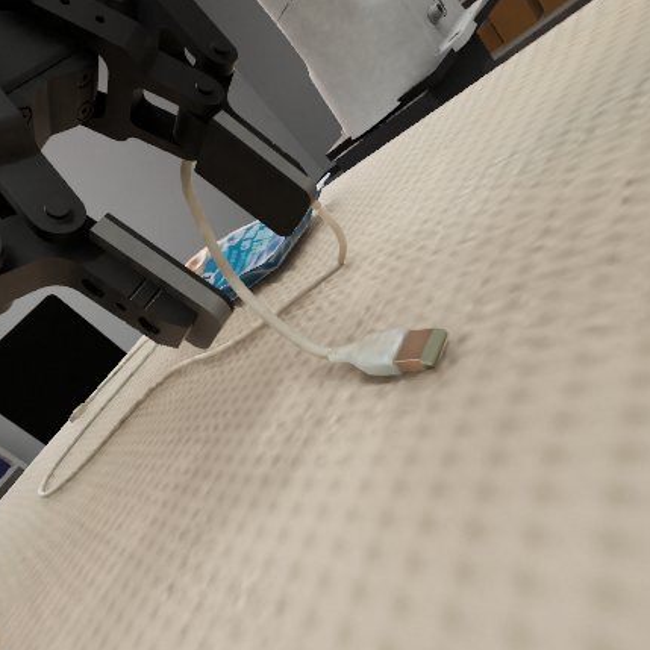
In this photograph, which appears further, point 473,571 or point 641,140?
point 641,140

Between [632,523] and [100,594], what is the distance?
0.185 meters

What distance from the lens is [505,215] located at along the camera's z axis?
0.170 metres

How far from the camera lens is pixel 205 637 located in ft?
0.393

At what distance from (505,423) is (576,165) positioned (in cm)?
10.2

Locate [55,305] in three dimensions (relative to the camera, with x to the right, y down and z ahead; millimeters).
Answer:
(-910, -65, 1575)

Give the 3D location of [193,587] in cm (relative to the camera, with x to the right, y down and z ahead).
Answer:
(-3.9, 7.8, 14.0)

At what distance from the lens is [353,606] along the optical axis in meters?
0.096

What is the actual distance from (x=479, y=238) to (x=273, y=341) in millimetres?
119

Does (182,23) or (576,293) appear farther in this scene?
(182,23)

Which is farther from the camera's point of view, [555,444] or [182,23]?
[182,23]

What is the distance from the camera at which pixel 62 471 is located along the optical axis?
39.9 centimetres

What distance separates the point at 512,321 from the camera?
12.6 centimetres

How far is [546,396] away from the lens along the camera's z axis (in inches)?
3.98

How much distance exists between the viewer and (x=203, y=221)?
184mm

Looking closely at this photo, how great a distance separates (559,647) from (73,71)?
16.0 centimetres

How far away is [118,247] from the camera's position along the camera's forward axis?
0.360 ft
